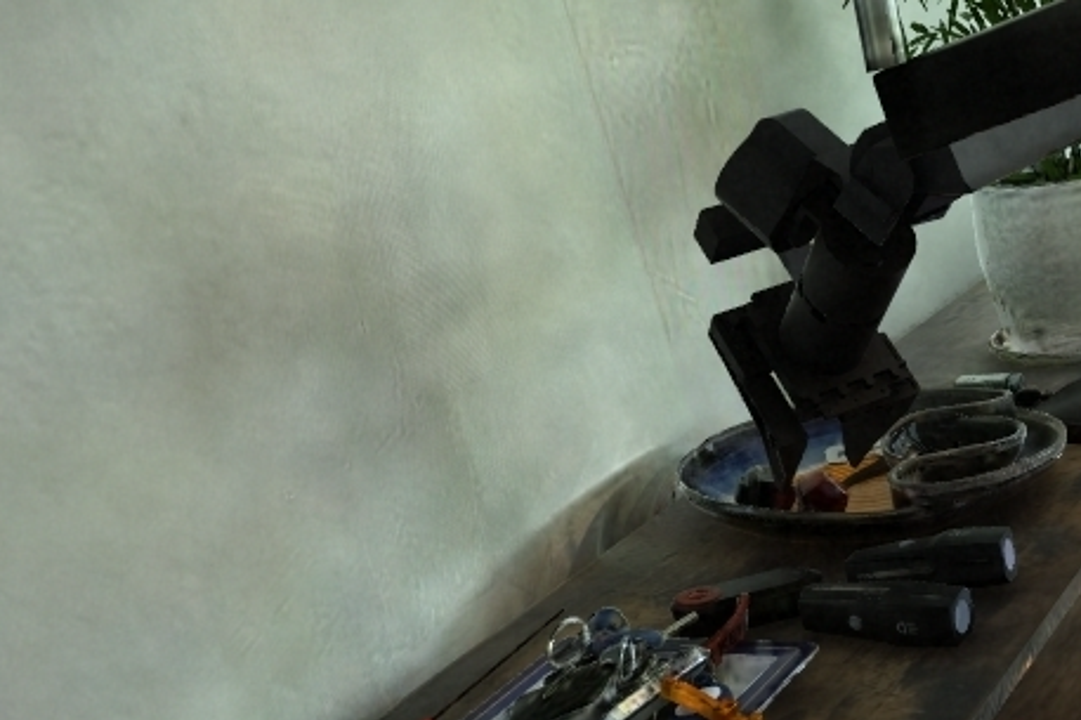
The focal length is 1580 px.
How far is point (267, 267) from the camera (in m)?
0.89
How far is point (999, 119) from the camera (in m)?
0.37
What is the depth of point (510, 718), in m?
0.85
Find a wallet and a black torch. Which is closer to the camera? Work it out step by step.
Wallet: at (1077, 407), depth: about 121.4 cm
Black torch: at (935, 603), depth: about 87.9 cm
Compare the depths: 87.9 < 121.4
Closer: black torch
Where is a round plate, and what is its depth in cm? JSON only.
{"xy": [950, 411], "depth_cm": 115.8}
